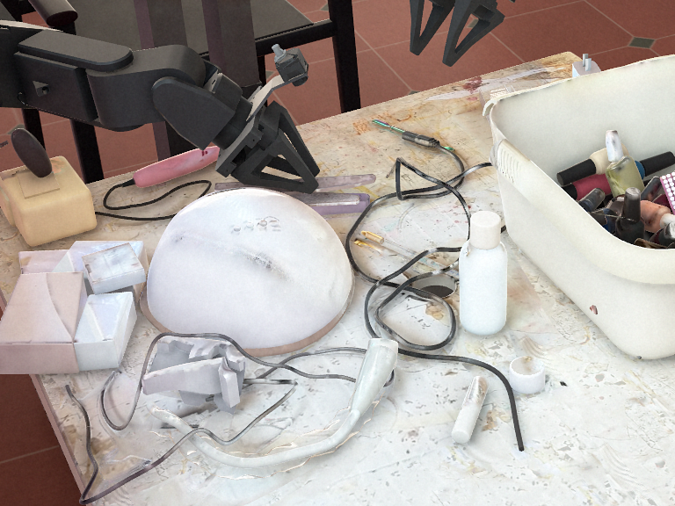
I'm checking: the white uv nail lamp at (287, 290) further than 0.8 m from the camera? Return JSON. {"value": true}
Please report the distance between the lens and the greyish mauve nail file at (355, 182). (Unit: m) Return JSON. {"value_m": 1.53}
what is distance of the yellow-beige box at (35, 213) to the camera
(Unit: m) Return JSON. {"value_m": 1.51}
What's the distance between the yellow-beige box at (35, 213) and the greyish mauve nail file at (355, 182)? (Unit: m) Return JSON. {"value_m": 0.33}
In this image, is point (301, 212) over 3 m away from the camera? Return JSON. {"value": false}
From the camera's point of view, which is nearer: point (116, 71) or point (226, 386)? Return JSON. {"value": "point (226, 386)"}
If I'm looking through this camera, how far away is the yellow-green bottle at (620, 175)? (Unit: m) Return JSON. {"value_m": 1.46}
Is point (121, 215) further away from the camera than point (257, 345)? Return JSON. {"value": true}
